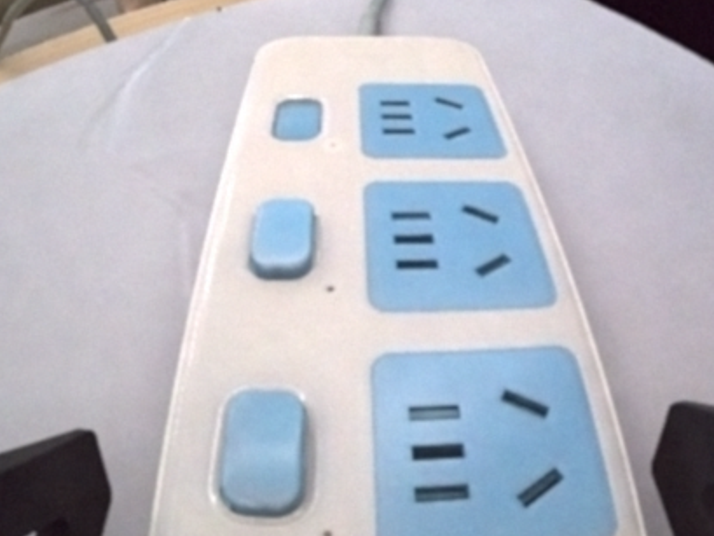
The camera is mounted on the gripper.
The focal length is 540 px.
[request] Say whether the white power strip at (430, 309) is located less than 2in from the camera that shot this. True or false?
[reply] false
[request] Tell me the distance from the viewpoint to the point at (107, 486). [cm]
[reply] 7.5
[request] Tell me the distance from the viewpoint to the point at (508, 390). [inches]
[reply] 3.2
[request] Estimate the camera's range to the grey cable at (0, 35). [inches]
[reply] 10.2
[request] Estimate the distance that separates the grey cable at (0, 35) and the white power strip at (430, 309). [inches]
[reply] 12.8
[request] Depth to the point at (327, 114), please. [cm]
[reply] 12.9
